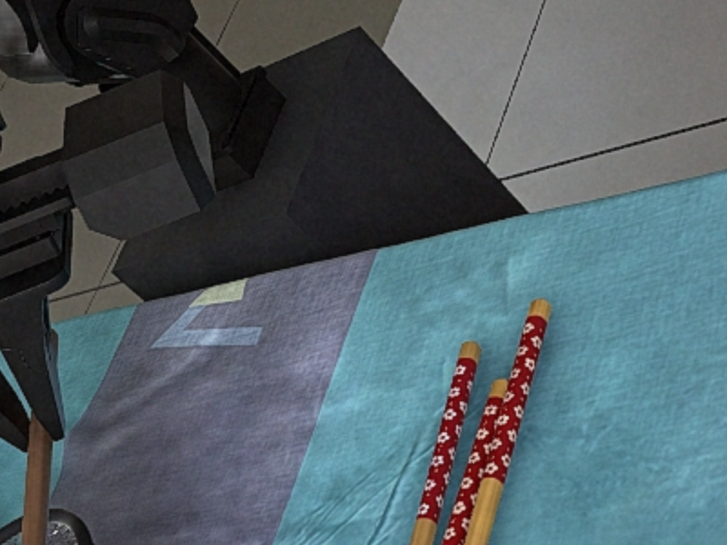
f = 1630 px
From the lens, the spot at pixel (635,153) is about 1942 mm away.
Behind the spot at pixel (302,108), at a greater camera distance, sits the spot at pixel (540,144), by 1180 mm.
Straight-line distance, the spot at pixel (567,418) to the spot at pixel (635,153): 1380 mm.
From where the picture was taken, the spot at pixel (567,418) is about 598 mm away.
The z-distance from the camera to the spot at pixel (337,413) is 694 mm.
The z-distance from the camera to the spot at pixel (137,442) is 782 mm.
